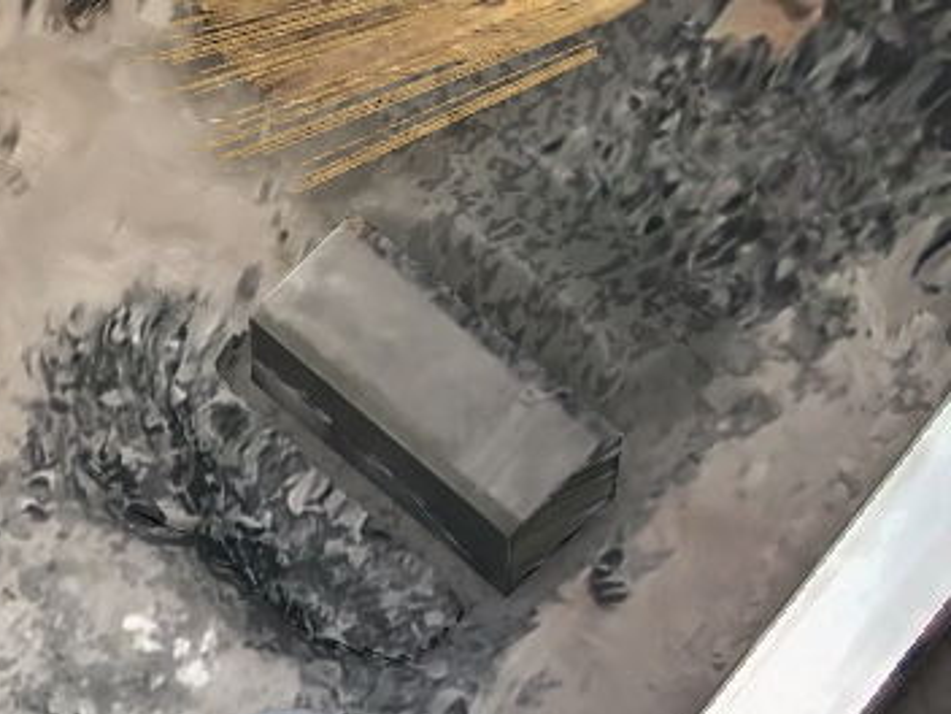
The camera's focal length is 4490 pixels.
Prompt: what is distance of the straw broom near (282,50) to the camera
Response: It's 2.61 m away.

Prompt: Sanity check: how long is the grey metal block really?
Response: It measures roughly 0.21 m.

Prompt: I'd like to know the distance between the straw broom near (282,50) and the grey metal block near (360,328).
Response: About 0.23 m.

